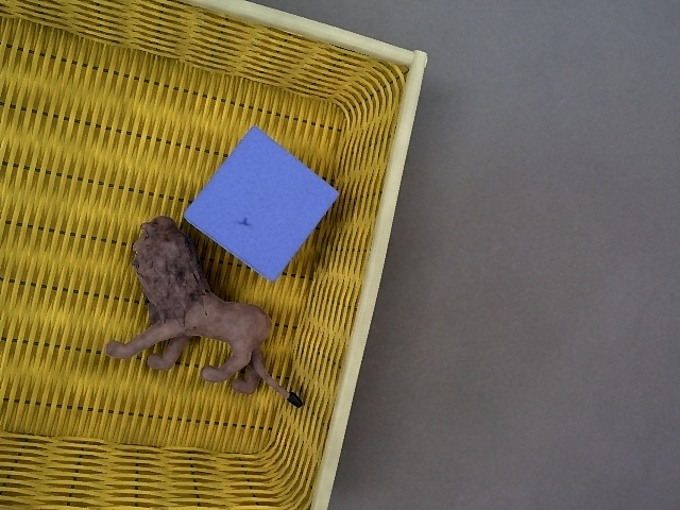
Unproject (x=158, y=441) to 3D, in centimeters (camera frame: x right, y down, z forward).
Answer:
(-11.4, 11.7, 34.1)

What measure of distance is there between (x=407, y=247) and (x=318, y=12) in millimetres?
171

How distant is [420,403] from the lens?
1.273ft

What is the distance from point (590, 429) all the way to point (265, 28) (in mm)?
373

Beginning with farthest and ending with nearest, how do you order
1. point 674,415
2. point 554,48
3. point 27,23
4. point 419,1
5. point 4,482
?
point 674,415 > point 554,48 > point 419,1 > point 27,23 > point 4,482

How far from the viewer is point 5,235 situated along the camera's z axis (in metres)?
0.320

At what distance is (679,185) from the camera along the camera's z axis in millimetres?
438

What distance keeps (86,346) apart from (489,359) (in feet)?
0.899

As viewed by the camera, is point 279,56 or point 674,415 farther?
point 674,415

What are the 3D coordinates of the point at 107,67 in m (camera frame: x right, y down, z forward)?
(-0.142, -0.114, 0.331)

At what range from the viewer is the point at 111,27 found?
318 mm

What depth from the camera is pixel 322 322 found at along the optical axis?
1.120 ft

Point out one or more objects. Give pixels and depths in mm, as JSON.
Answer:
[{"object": "brown toy animal", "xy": [170, 283], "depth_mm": 304}]

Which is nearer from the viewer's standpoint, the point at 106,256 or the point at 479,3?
the point at 106,256

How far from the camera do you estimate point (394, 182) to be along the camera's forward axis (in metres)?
0.309

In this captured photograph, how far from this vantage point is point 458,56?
390 mm

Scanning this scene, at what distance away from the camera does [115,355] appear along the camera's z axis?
0.299 meters

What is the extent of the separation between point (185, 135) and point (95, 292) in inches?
4.40
